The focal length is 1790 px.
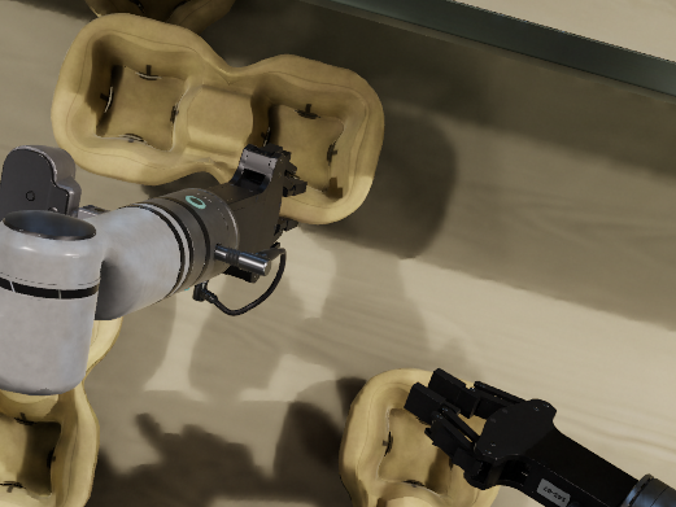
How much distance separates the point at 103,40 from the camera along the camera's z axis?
122.4 centimetres

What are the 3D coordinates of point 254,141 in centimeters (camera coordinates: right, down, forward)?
(-5.7, -7.6, 123.1)

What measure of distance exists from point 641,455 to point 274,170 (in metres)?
0.364

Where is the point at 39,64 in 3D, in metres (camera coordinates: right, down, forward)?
(-0.219, -0.139, 1.327)

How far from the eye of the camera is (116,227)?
0.964m

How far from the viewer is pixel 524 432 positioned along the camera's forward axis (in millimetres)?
1083

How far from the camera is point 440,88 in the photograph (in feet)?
4.382

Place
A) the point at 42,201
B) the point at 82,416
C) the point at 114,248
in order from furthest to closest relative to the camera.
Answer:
the point at 82,416
the point at 42,201
the point at 114,248

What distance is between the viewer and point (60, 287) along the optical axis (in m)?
0.895

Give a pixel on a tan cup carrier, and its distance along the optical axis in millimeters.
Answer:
[126, 49], 1232 millimeters

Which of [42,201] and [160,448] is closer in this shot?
[42,201]

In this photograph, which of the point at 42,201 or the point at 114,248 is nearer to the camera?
the point at 114,248

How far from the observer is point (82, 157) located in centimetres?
121.0

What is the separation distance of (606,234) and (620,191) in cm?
3.4

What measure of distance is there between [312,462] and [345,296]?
0.123 m

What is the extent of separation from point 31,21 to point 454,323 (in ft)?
1.254

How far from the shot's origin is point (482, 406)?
111.6 cm

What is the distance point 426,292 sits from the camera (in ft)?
4.305
